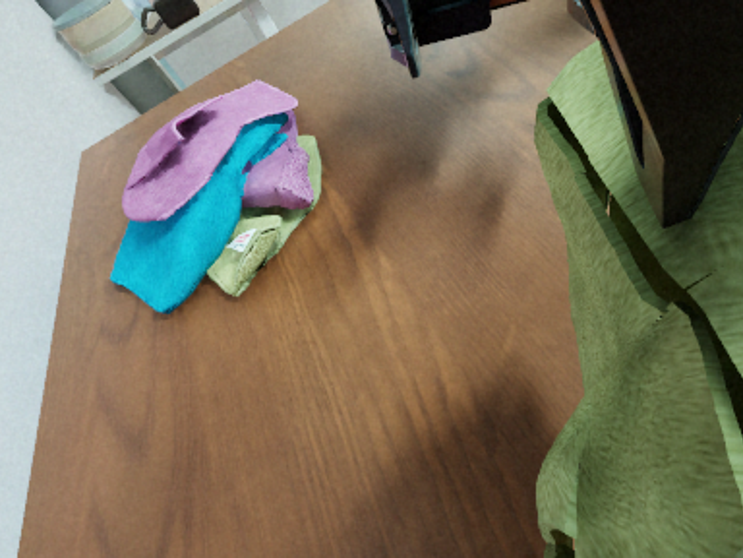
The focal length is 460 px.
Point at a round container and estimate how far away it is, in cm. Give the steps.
Pixel: (118, 12)
Endpoints: (69, 45), (129, 11)
Span in the image = √((129 − 69)² + (45 − 11)²) = 69 px
True span ≈ 15.7 cm
Depth = focal length × true span / span in the image = 460 × 15.7 / 69 = 104.7 cm
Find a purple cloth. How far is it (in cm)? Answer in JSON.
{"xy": [204, 136], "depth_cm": 47.9}
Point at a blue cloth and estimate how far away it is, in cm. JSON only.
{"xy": [151, 250], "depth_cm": 48.3}
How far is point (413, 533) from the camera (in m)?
0.255
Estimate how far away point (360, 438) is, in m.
0.300
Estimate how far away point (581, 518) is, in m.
0.109
